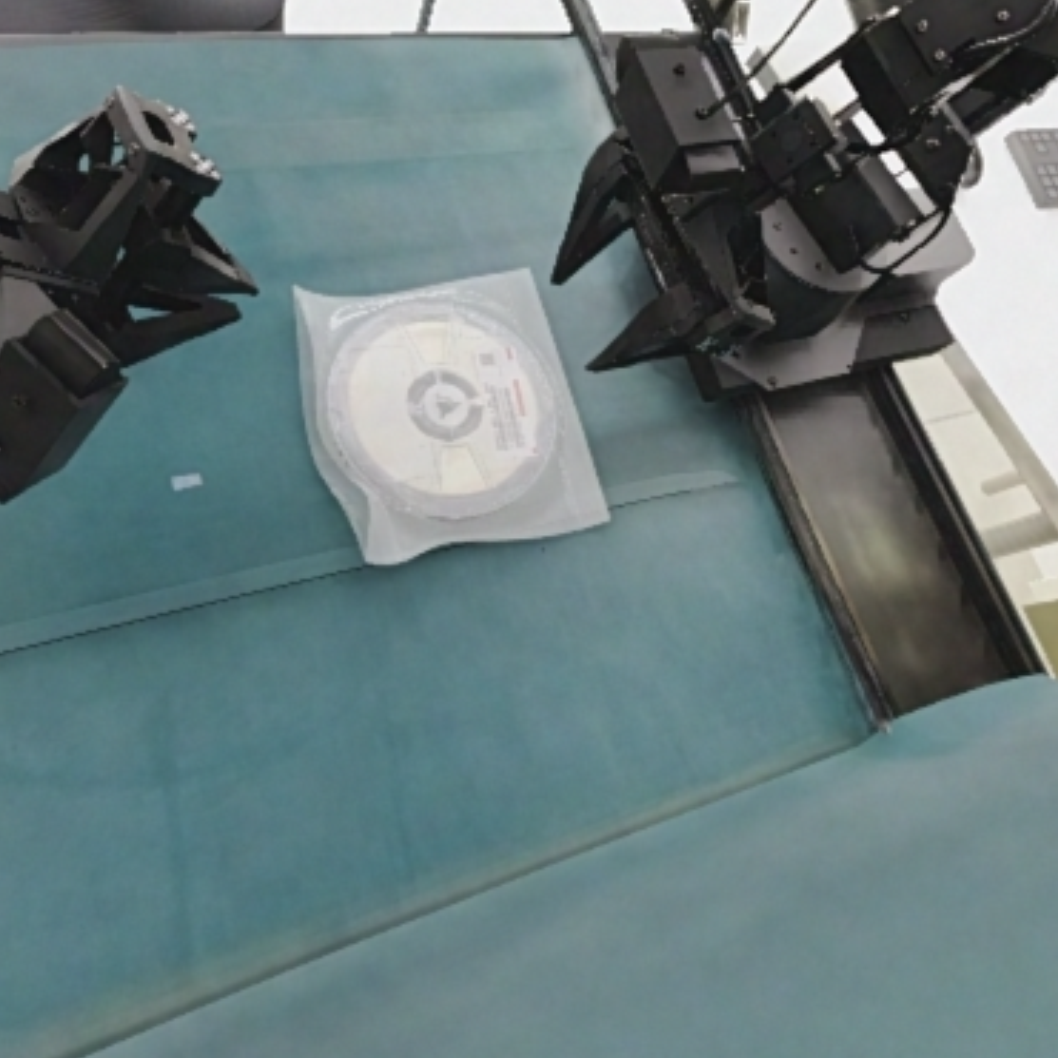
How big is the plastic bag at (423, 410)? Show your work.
Physical span ~ 21.3 cm
Edges: (308, 431), (567, 385)
Apparent span = sqrt((567 - 308)**2 + (431 - 385)**2) = 263 px
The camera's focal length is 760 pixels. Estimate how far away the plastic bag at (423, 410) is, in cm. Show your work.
Distance from the camera = focal length * physical span / apparent span = 760 * 21.3 / 263 = 61.6 cm
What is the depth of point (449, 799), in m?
0.503
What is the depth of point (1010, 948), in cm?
27.7
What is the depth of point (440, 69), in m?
0.702
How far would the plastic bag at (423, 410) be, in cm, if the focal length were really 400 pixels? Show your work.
Distance from the camera = focal length * physical span / apparent span = 400 * 21.3 / 263 = 32.4 cm
